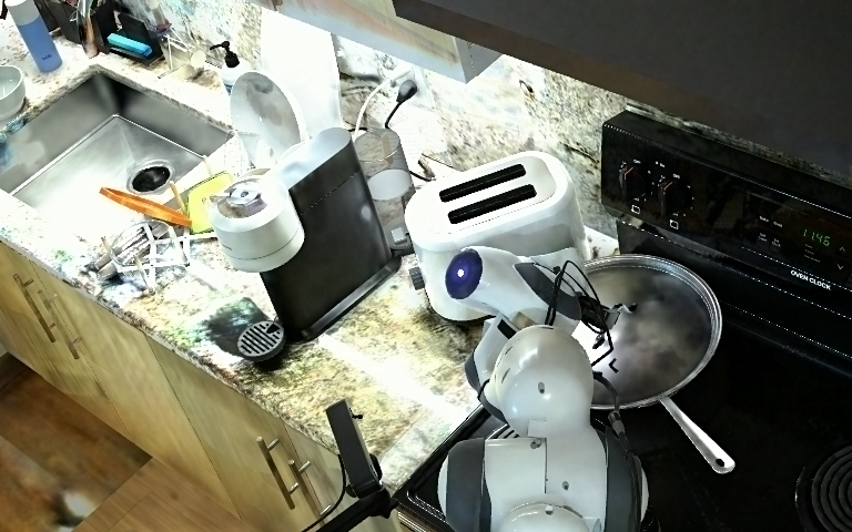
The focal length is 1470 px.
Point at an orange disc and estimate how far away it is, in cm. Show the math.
Location: (153, 211)
Edge pixels: (100, 191), (192, 222)
Apparent size = √((192 − 100)² + (222 − 191)²) = 97 px
Actual size ≈ 18.1 cm
Distance from the camera = focal length × actual size / apparent size = 1470 × 18.1 / 97 = 274.3 cm
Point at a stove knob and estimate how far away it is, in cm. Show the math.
Location: (668, 194)
Edge pixels: (670, 179), (676, 212)
Apparent size = √((676 − 670)² + (212 − 179)²) = 34 px
Actual size ≈ 5.1 cm
Distance from the camera = focal length × actual size / apparent size = 1470 × 5.1 / 34 = 220.5 cm
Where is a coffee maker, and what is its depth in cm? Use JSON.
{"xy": [328, 216], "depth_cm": 244.8}
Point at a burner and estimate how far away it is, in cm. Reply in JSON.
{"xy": [829, 473], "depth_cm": 201.2}
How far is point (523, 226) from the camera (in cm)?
234.3
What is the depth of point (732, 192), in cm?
209.7
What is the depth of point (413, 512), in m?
2.14
